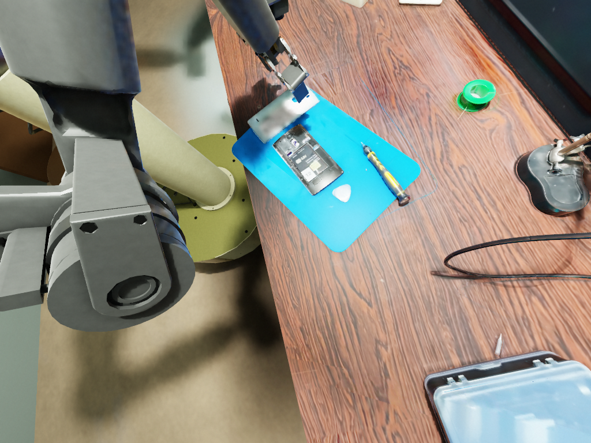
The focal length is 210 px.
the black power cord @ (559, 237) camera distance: 17.0 cm.
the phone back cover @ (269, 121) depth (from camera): 42.8 cm.
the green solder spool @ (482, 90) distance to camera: 35.1 cm.
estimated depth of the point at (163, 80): 160.7 cm.
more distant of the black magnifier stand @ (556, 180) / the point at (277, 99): The point at (277, 99).
